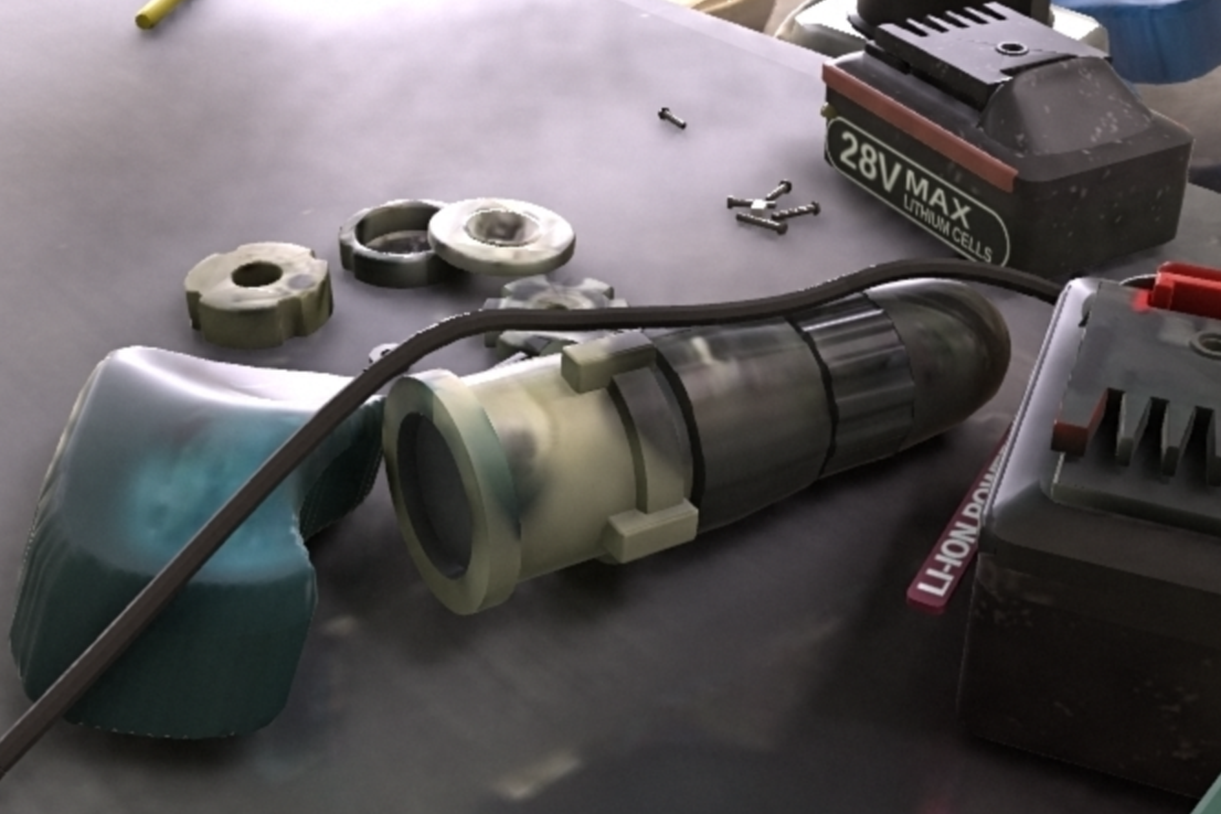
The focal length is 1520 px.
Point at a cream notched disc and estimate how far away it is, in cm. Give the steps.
Location: (218, 299)
Endpoints: (188, 307), (330, 284)
Span in the image = √((330 − 188)² + (307 − 284)²) = 144 px
Actual span ≈ 4.0 cm
Distance = focal length × actual span ÷ span in the image = 1520 × 4.0 ÷ 144 = 42.2 cm
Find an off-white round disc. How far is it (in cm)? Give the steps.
Location: (505, 242)
Endpoints: (427, 238), (575, 238)
Span in the image = 575 − 427 = 148 px
Actual span ≈ 4.4 cm
Distance = focal length × actual span ÷ span in the image = 1520 × 4.4 ÷ 148 = 45.2 cm
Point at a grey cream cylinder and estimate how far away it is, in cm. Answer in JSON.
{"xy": [739, 445], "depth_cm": 32.6}
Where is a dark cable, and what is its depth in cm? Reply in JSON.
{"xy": [211, 529], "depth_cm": 29.0}
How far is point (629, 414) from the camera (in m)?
0.313
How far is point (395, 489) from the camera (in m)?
0.333
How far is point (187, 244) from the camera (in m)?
0.475
